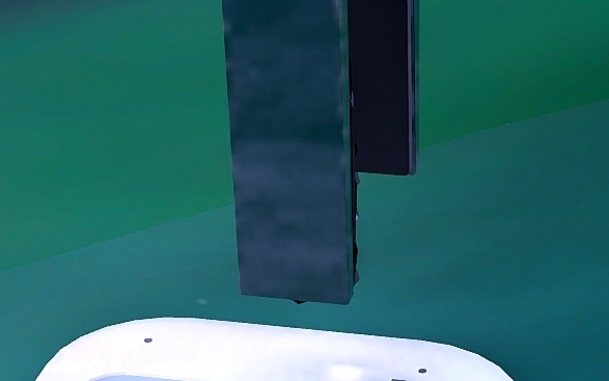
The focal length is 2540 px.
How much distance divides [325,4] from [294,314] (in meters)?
0.120

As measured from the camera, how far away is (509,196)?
57.5 centimetres

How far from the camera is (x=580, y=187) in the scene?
0.578m

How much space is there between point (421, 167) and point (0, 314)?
0.113 metres

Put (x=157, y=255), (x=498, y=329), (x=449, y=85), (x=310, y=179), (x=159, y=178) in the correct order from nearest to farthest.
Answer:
(x=310, y=179) < (x=498, y=329) < (x=157, y=255) < (x=159, y=178) < (x=449, y=85)

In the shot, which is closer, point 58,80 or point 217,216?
point 217,216

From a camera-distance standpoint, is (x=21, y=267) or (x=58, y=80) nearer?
(x=21, y=267)

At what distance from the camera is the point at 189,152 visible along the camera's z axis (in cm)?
60.1

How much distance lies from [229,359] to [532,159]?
0.130 m

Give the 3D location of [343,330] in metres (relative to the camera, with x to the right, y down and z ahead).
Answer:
(0.008, 0.029, 0.521)

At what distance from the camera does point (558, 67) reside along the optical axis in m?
0.641

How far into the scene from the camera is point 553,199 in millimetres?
573

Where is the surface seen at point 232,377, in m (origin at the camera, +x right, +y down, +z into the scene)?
(-0.014, 0.036, 0.483)

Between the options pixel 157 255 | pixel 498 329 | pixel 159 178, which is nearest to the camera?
pixel 498 329

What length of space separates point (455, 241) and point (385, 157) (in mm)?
66

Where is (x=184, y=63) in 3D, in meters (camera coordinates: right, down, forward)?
(-0.031, -0.032, 0.650)

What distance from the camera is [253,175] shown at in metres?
0.442

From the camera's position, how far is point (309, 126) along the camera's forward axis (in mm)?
434

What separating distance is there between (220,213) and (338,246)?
13.0 centimetres

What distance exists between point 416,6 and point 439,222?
9.0cm

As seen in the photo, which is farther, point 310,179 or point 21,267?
point 21,267

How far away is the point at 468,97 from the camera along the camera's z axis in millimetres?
626

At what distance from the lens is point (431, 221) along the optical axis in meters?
0.565
